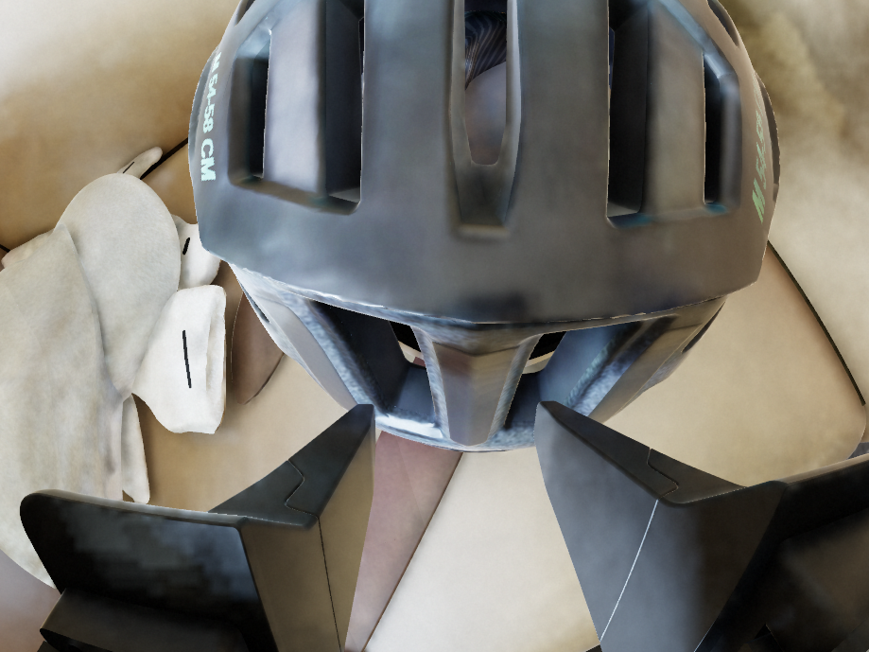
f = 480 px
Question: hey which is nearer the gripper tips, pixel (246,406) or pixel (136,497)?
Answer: Pixel (246,406).

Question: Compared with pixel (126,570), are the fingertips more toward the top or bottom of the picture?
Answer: Top.

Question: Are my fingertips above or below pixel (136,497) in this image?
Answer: Above.

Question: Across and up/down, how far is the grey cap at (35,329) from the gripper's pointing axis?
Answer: Left: 23.0 cm and down: 1.6 cm.

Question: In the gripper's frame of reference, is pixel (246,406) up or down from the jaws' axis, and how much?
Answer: Down: 6.8 cm.

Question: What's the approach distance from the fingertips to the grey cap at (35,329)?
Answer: 11.2 cm.

